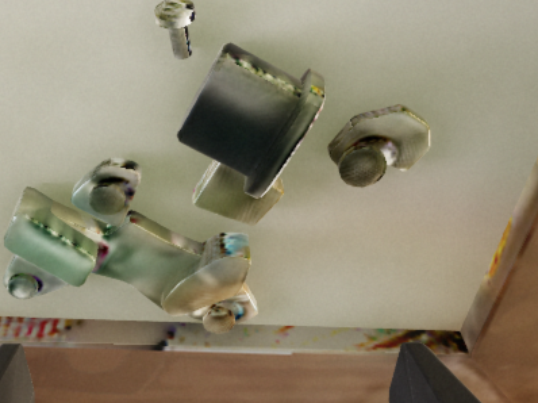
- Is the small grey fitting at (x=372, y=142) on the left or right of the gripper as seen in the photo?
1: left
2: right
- 2: right
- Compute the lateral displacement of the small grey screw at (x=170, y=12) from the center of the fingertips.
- left: 0.6 centimetres
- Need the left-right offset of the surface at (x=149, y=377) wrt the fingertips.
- left: 1.3 centimetres
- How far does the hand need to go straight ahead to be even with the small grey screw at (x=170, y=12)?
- 2.4 centimetres
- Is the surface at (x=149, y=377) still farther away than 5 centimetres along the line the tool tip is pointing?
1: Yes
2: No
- 2: No
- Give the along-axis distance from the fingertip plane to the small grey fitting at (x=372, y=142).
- 2.6 centimetres
